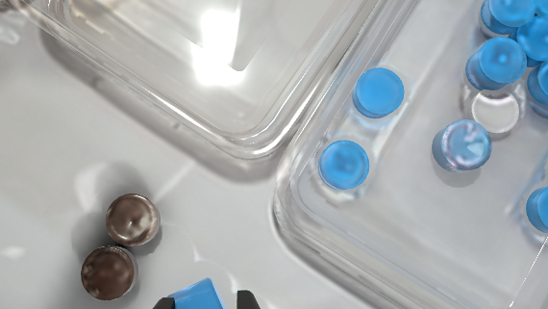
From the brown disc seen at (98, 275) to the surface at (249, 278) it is 0.057m.
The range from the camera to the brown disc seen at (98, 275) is 0.203m.
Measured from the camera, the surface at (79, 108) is 0.224m away.
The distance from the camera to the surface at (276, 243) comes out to 0.220m.
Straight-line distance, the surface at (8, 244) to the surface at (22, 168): 0.030m.
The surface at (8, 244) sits 0.214m from the camera.
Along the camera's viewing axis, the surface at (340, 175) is 0.214m out.
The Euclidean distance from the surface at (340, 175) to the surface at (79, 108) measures 0.108m.
